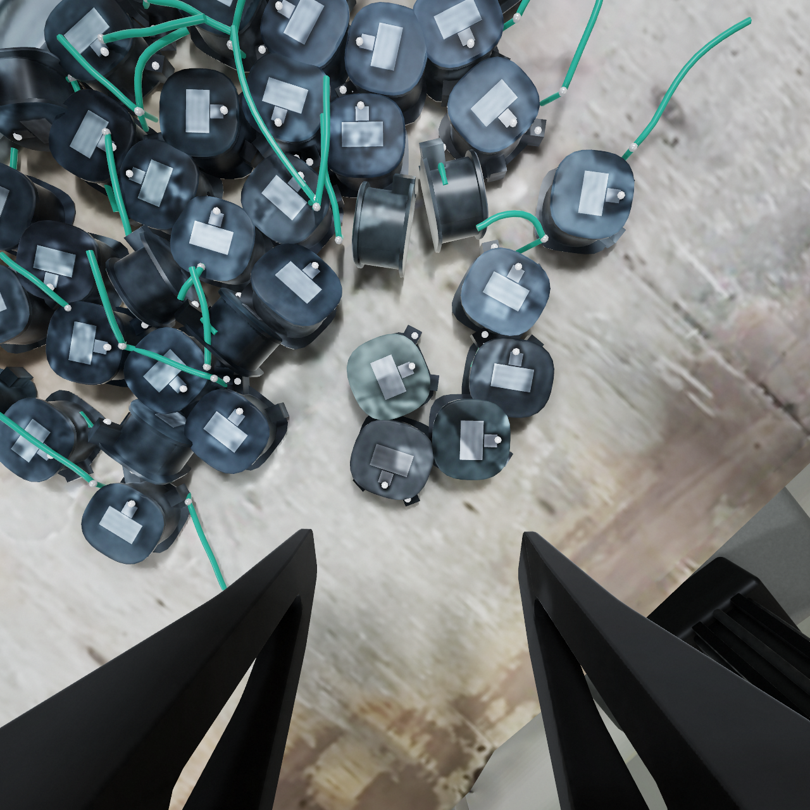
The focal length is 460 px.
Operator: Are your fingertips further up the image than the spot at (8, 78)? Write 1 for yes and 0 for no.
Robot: 0
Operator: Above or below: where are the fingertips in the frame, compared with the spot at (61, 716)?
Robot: above
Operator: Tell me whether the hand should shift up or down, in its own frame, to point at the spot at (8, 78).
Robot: up
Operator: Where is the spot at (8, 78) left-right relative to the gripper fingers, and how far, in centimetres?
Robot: 15.9 left
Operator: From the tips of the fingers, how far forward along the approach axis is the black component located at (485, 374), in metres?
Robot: 0.093
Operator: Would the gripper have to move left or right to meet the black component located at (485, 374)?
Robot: right
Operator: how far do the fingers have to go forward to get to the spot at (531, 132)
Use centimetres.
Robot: 14.1
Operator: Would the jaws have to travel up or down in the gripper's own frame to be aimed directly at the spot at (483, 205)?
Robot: up
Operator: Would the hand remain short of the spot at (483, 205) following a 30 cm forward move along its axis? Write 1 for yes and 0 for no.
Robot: 0
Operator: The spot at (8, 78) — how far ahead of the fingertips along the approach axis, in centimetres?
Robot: 12.5
